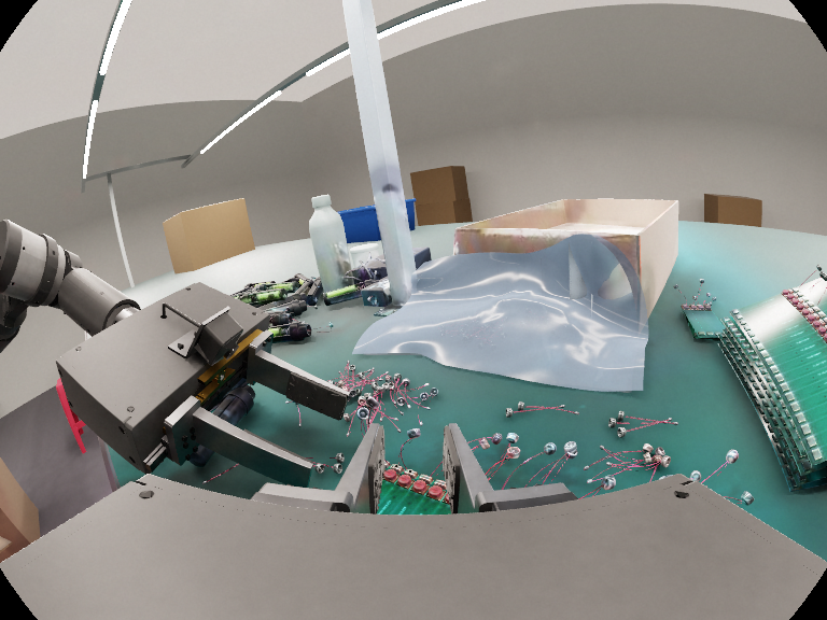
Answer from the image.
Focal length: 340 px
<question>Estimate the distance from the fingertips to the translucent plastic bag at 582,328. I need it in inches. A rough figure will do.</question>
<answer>9</answer>
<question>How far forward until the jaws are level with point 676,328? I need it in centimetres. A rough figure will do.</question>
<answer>15</answer>
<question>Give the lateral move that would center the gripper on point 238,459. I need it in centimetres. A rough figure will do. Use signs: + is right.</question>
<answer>-10</answer>
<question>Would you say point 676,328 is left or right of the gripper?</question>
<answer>right</answer>
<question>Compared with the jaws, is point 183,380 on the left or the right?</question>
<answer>left</answer>
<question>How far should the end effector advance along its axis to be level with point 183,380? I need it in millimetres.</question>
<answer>7</answer>
